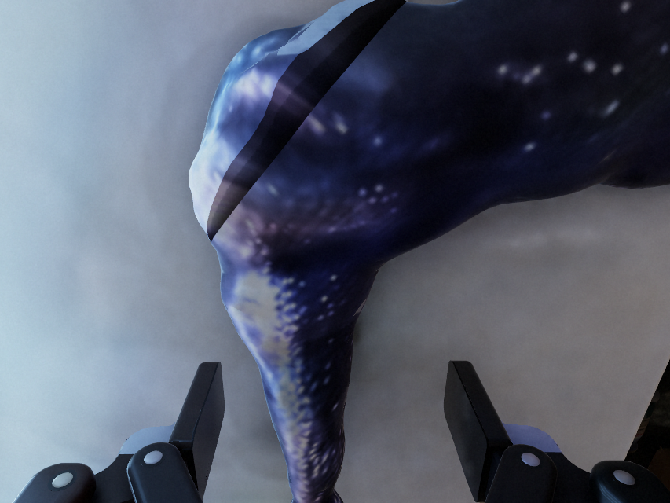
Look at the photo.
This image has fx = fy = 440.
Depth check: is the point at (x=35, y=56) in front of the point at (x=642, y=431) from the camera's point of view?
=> yes
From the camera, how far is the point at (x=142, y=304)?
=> 198 mm
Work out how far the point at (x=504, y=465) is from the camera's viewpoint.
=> 103 mm
